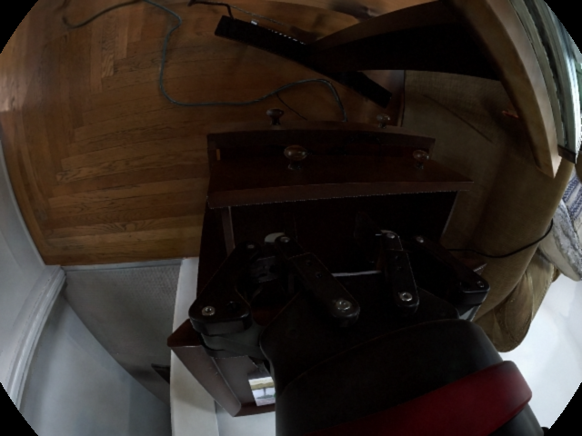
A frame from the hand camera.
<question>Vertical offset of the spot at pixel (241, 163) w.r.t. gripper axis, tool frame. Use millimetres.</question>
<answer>26 mm up</answer>
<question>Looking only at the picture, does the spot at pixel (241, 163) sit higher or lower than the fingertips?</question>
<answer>higher</answer>
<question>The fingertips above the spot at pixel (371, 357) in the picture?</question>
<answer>yes</answer>
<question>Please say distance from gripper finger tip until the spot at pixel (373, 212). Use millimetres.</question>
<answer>~225 mm</answer>
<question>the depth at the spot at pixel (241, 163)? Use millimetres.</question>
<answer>~257 mm</answer>
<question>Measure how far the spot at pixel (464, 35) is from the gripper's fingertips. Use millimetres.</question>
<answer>~244 mm</answer>
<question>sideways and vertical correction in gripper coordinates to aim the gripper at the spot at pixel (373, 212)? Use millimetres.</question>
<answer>123 mm right; 69 mm down</answer>
